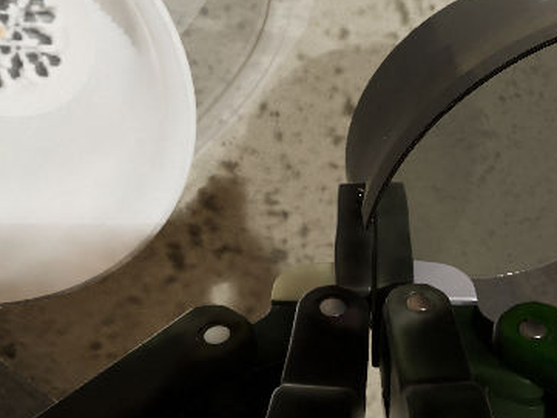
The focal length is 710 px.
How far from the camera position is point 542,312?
11.7 centimetres

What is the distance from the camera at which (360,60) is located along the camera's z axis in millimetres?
277

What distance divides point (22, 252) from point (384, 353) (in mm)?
169

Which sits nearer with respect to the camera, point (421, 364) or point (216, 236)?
point (421, 364)

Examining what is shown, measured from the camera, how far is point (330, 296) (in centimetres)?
12.5

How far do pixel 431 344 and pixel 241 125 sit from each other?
0.628ft

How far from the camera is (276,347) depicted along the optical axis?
122 mm

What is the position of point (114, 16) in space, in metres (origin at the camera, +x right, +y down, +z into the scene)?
(-0.056, -0.067, 0.253)

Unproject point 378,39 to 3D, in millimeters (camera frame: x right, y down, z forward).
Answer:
(39, -66, 272)

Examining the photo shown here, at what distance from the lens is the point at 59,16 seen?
260mm

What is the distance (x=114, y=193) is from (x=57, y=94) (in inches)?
2.01

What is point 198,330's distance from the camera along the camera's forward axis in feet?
0.395

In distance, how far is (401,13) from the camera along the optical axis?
0.266 m

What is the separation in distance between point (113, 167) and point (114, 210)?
0.021 metres

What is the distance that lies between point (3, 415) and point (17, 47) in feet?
0.655

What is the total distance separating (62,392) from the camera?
376 millimetres

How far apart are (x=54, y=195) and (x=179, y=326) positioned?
0.165 metres

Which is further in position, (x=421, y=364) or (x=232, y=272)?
(x=232, y=272)

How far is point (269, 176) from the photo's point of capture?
306 mm

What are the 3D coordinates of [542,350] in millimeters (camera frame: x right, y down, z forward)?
(42, 23, 111)
